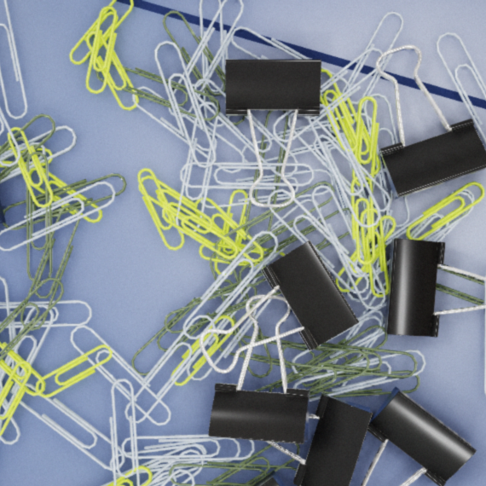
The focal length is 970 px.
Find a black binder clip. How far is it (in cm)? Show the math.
Position in the image: (334, 431)
Endpoints: (300, 485), (329, 395)
Size in the image = sqrt((329 - 300)^2 + (485 - 395)^2) = 95 px
Physical size ≈ 3.2 cm
Depth = focal length * physical size / size in the image = 970 * 3.2 / 95 = 32.7 cm
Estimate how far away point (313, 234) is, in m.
0.337
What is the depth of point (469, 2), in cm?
33.2
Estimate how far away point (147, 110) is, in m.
0.342
